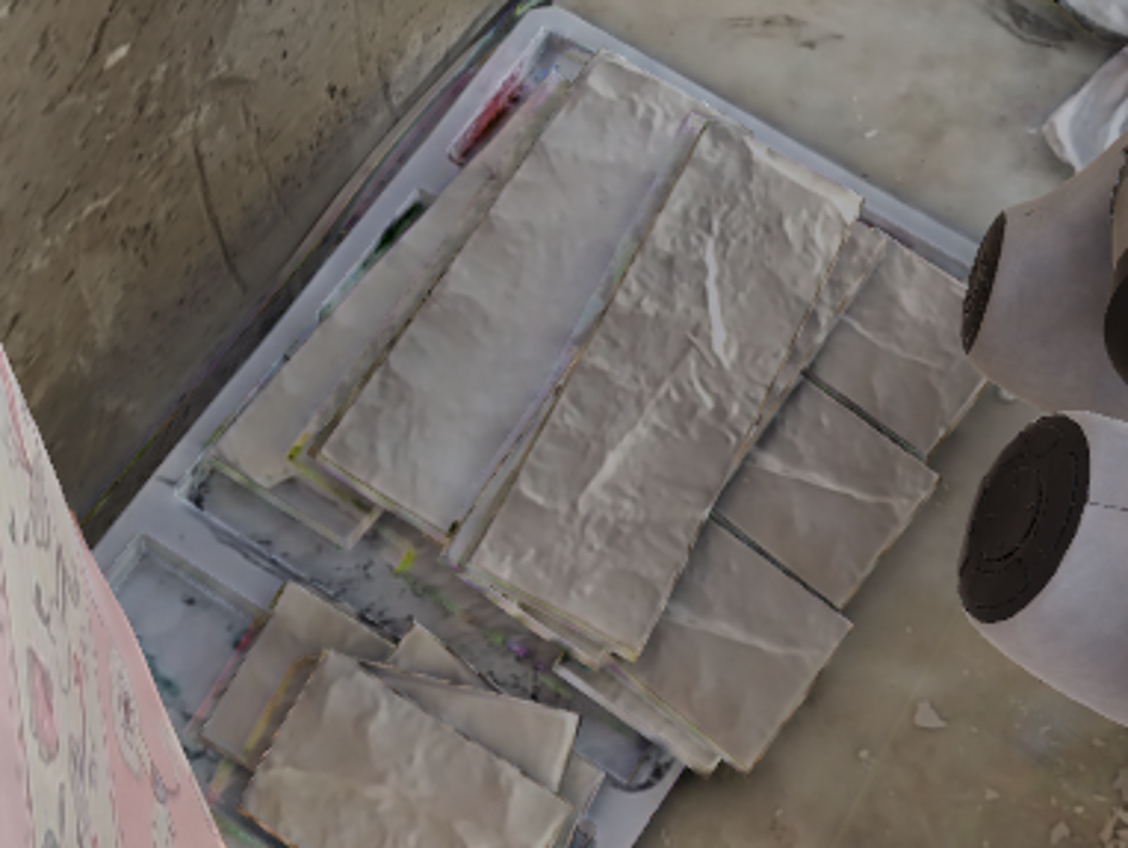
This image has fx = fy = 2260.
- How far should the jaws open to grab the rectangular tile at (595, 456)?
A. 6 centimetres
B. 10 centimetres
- B
